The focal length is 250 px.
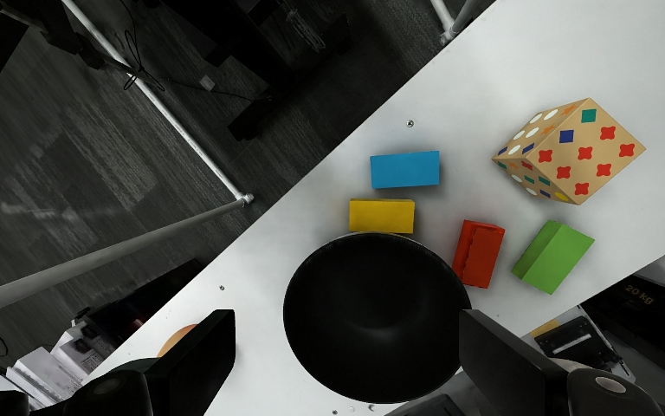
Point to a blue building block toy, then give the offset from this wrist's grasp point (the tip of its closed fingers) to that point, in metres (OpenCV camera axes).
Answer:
(422, 164), offset (0.081, -0.089, 0.130)

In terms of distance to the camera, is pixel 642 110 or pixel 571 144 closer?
pixel 571 144

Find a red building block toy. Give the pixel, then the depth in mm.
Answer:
(472, 245), 243 mm

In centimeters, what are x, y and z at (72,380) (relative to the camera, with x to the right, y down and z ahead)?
(-72.2, 47.7, 68.5)

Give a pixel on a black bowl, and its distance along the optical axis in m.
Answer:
[402, 342], 0.280 m

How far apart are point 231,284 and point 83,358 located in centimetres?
77.6

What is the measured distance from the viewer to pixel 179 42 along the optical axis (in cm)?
110.4

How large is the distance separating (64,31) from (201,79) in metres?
0.941

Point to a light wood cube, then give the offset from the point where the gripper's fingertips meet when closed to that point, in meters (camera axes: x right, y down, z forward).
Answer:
(571, 153), offset (0.177, -0.089, 0.082)

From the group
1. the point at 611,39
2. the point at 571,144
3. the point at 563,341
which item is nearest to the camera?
the point at 571,144

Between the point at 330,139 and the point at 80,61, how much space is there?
1264 mm

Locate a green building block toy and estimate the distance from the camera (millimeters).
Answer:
[552,258], 235 millimeters

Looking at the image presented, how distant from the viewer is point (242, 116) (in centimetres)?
101.8

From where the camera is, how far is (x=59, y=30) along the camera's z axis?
291mm

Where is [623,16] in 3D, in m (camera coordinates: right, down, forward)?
(0.254, -0.166, 0.215)

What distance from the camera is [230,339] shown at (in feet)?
0.293

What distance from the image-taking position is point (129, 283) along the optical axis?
4.544ft

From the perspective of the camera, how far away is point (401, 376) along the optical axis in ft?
0.839

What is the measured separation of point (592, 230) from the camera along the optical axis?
248 mm

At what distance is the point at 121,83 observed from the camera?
117.6cm

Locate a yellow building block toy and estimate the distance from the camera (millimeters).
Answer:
(377, 215), 251 millimeters

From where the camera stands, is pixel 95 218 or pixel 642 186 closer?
pixel 642 186

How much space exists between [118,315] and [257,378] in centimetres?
83.6
